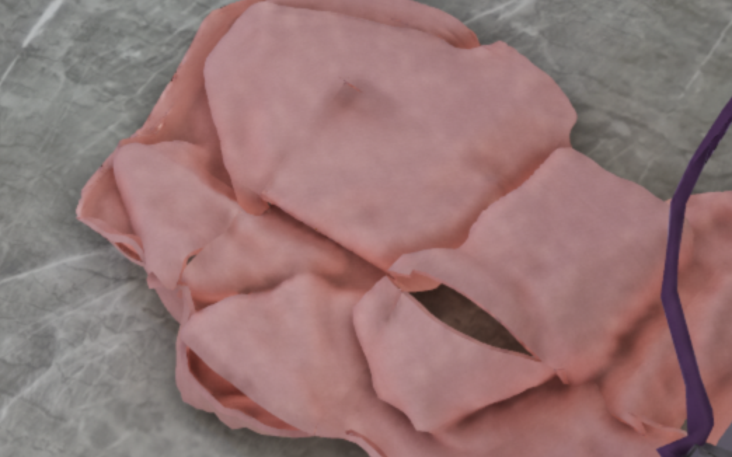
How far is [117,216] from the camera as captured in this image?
36.24 inches

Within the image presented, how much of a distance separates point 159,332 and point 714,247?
9.55 inches

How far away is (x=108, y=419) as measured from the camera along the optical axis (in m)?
0.916

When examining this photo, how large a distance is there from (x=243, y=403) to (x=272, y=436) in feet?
0.075

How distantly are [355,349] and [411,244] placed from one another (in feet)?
0.167

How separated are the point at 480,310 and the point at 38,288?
0.661ft

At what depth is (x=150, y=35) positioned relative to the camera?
100.3 centimetres

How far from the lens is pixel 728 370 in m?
0.874

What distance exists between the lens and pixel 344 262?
90.2cm

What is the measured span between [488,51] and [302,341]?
0.533 ft

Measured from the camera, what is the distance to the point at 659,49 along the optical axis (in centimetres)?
95.4

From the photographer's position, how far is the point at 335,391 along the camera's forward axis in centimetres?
85.7

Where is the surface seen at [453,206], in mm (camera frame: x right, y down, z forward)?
(36, -9, 885)

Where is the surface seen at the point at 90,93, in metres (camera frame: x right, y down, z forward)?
(-0.130, -0.064, 0.994)

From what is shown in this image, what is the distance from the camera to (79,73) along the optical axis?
1000 mm

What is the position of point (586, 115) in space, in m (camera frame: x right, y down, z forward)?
(0.098, -0.050, 0.945)

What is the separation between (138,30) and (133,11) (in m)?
0.011

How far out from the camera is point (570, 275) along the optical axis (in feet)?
2.773
